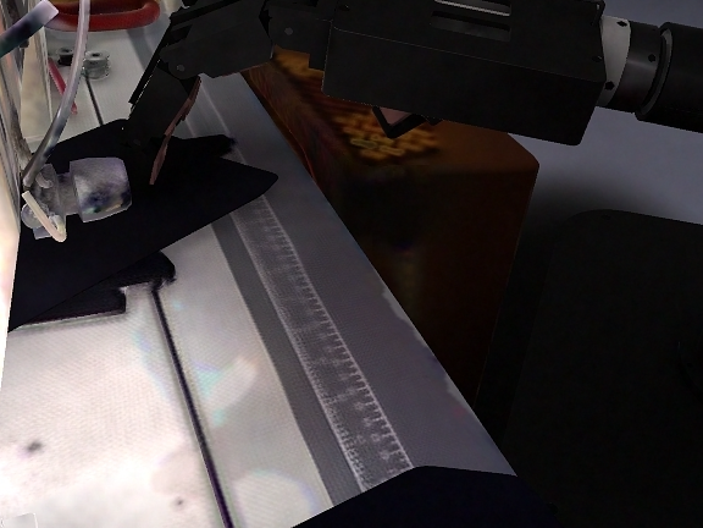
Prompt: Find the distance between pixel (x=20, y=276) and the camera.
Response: As far as I can tell, pixel (x=20, y=276) is 43.5 cm from the camera.

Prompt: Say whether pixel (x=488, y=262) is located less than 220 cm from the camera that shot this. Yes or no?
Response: yes

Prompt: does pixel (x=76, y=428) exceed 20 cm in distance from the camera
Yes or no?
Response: yes

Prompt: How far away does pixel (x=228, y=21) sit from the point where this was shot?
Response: The z-distance from the camera to pixel (x=228, y=21) is 41.4 cm.

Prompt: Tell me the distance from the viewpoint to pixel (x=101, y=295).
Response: From the viewpoint of this photo, pixel (x=101, y=295) is 43.2 cm away.

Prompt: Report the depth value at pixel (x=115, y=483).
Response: Along the camera's viewing axis, pixel (x=115, y=483) is 34.1 cm out.

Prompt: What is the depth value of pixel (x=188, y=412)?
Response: Along the camera's viewing axis, pixel (x=188, y=412) is 37.2 cm out.

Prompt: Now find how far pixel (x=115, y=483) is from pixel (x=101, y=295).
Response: The segment joining pixel (x=101, y=295) and pixel (x=115, y=483) has a length of 12.1 cm.

